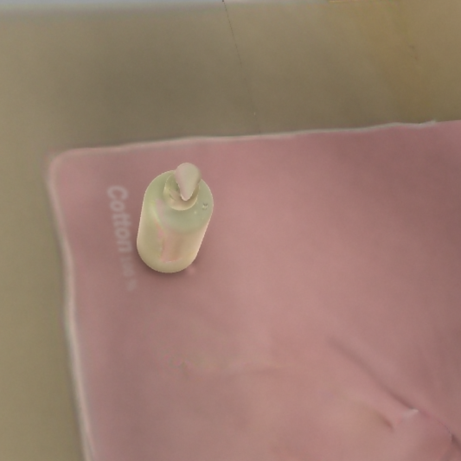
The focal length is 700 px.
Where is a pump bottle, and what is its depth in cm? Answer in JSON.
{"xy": [173, 232], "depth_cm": 71.1}
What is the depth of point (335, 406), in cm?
79.9
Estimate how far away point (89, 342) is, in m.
0.757
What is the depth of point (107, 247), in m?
0.805
